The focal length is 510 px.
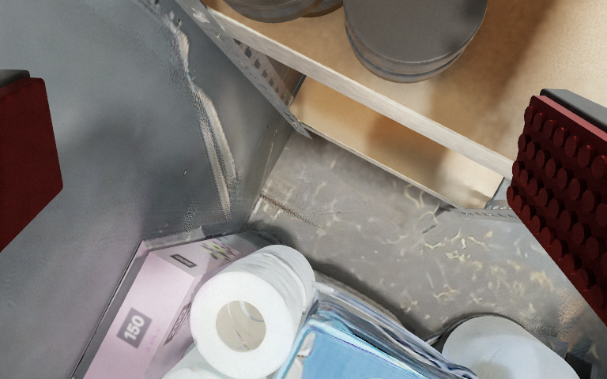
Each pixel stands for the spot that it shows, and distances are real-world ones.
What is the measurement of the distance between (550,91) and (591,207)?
28 mm

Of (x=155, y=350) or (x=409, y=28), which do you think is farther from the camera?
(x=155, y=350)

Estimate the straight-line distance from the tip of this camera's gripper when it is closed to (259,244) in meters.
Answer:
0.785

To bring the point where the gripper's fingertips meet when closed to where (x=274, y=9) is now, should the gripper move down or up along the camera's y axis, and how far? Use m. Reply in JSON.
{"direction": "up", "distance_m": 0.079}

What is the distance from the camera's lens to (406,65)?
282mm

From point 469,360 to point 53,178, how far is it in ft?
2.450

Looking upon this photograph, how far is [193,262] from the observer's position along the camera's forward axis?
0.562m

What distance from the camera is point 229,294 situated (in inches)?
19.66

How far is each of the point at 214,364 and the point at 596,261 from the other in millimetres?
478

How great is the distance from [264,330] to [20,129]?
20.12 inches

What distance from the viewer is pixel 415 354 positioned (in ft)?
2.045

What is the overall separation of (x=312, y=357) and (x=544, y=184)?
19.09 inches

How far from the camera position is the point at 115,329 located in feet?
1.710

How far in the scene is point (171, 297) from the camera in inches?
20.29

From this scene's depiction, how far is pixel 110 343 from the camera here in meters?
0.522

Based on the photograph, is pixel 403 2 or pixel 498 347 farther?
pixel 498 347

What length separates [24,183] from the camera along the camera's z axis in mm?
83

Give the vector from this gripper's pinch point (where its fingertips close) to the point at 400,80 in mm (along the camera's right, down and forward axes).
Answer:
(64, -54, 216)

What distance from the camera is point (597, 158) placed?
6.8 centimetres

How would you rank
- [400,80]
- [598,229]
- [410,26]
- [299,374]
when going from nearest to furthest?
1. [598,229]
2. [410,26]
3. [400,80]
4. [299,374]

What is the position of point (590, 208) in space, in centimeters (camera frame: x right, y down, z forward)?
(3.9, 0.3, 7.0)

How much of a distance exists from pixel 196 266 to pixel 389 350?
0.762 feet

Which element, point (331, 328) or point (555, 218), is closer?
point (555, 218)

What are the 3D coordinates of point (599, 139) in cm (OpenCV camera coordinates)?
(4.0, -0.7, 7.0)

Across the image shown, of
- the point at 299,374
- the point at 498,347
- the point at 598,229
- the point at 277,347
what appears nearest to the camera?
the point at 598,229

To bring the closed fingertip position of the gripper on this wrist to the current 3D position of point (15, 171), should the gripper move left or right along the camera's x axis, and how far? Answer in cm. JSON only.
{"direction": "left", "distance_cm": 4.2}

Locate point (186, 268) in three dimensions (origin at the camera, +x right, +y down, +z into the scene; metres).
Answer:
(-0.121, 0.081, 0.529)
